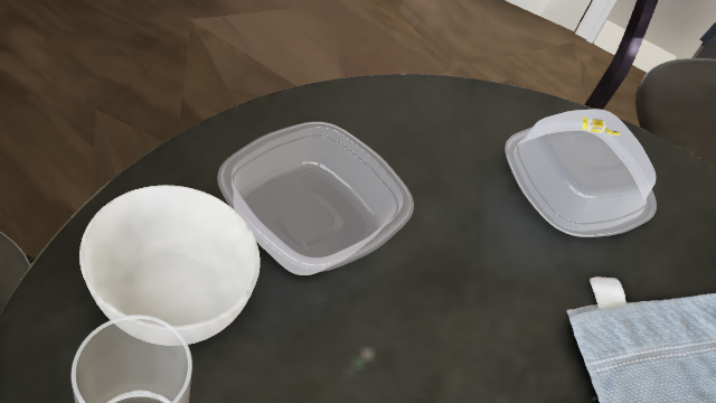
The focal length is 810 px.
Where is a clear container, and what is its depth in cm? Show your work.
Pixel: (614, 168)
Opposite edges: (552, 115), (617, 233)
Apparent size = √((617 - 552)² + (233 - 115)²) = 135 px
Actual size ≈ 16.4 cm
Distance = focal length · actual size / apparent size = 810 · 16.4 / 135 = 98.4 cm
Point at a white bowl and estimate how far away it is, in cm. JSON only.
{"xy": [184, 241], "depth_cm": 82.7}
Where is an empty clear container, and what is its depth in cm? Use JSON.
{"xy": [349, 204], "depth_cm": 92.6}
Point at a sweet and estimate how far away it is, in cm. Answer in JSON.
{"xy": [593, 122], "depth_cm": 98.5}
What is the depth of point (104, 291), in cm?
76.7
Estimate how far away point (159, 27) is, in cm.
209.4
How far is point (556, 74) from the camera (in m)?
2.319
